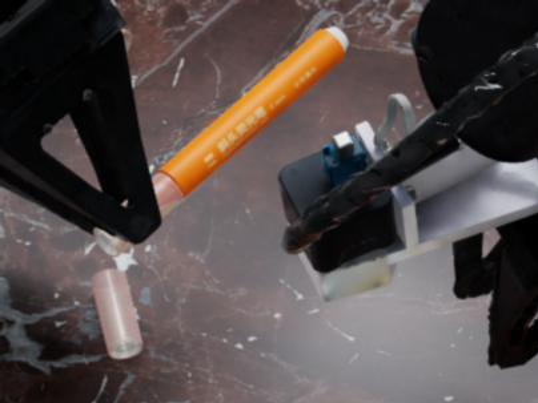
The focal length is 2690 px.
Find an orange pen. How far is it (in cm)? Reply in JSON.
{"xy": [282, 79], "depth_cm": 107.0}
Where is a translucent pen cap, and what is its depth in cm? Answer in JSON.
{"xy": [113, 305], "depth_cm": 108.6}
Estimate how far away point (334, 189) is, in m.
0.863
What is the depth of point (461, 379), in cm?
107.0
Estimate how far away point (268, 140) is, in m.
1.142
